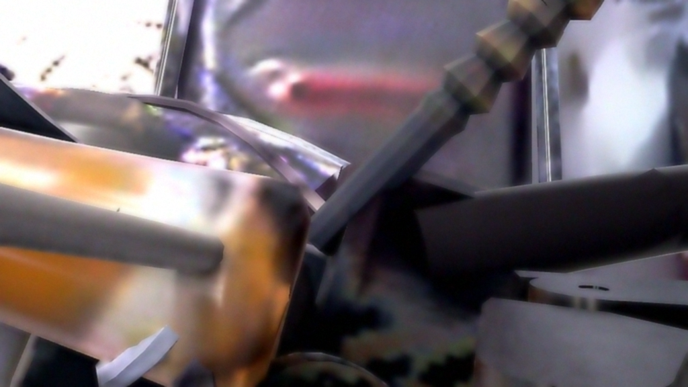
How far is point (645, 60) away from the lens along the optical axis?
530 mm

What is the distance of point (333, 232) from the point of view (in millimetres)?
160

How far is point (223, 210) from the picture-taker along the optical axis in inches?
4.77

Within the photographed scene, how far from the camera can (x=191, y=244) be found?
0.360 ft

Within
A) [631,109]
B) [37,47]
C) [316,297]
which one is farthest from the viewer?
[631,109]

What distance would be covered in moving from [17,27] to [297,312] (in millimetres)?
178

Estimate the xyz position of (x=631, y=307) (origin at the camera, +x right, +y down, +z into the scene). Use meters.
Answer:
(0.026, 0.010, 0.068)

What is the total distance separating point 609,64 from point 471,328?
47.5cm

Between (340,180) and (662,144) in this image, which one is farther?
(662,144)

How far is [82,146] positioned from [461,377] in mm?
84

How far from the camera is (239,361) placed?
0.12 metres

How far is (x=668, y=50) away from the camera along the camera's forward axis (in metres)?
0.51

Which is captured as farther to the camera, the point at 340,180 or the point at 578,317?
the point at 340,180

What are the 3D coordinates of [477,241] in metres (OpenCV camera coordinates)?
(0.028, 0.010, 0.154)

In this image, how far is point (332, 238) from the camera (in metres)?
0.16

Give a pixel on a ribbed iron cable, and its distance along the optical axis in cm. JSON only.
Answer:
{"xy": [420, 139], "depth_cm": 15.5}

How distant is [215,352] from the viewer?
0.384 feet

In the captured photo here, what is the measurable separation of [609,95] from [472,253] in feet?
1.51
